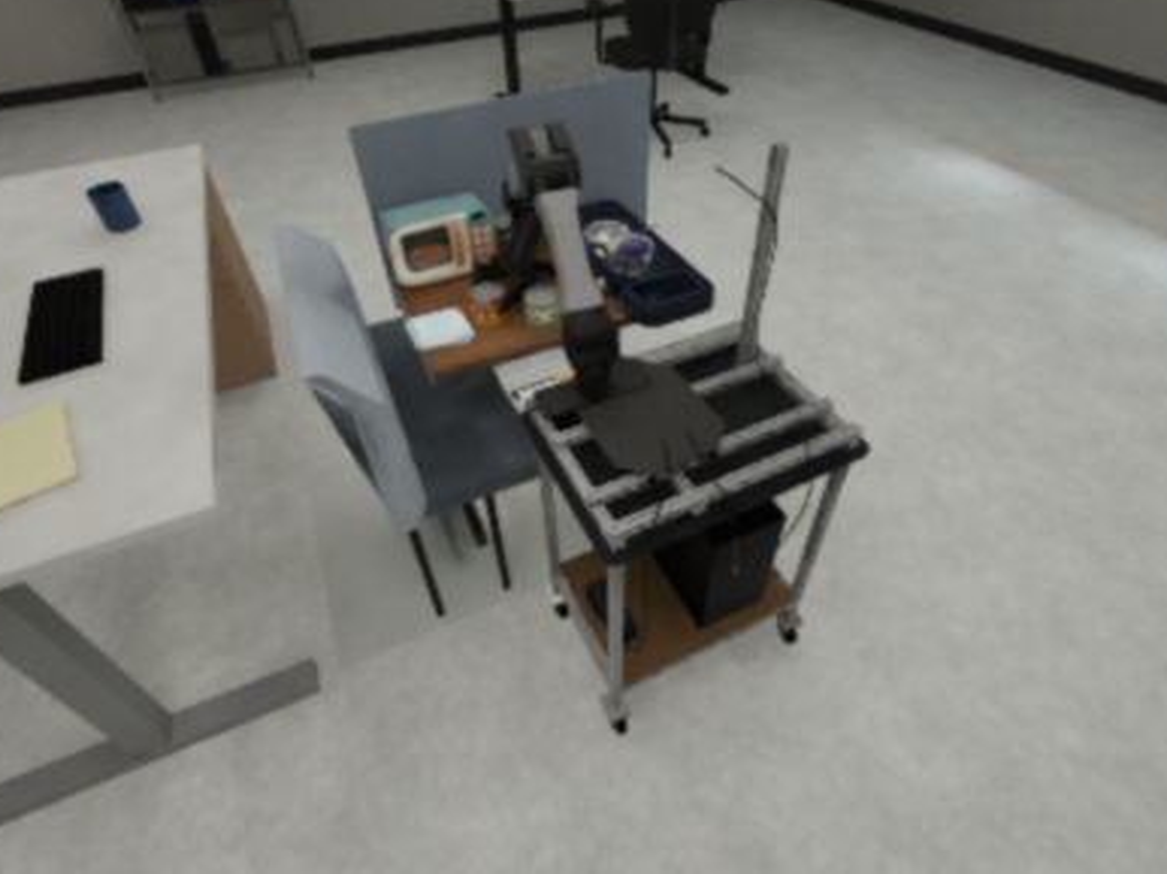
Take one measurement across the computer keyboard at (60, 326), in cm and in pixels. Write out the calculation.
Real span ≈ 14.1 cm
Edges: (27, 326), (102, 326)
Apparent span = 102 - 27 = 75 px
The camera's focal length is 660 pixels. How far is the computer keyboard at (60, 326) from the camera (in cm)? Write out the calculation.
Depth = focal length * real span / apparent span = 660 * 14.1 / 75 = 124.1 cm
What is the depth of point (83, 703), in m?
1.187
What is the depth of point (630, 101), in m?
1.491
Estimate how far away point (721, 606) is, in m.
1.333
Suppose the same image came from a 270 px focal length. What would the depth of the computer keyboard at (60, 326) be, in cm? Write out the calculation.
Depth = focal length * real span / apparent span = 270 * 14.1 / 75 = 50.8 cm
